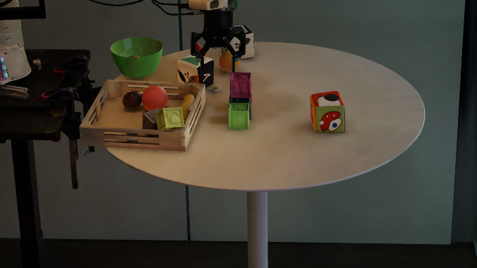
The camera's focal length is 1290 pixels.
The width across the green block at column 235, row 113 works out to 6 centimeters.
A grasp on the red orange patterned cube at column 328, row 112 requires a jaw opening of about 9 centimeters.
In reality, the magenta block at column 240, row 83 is 6 centimeters wide.
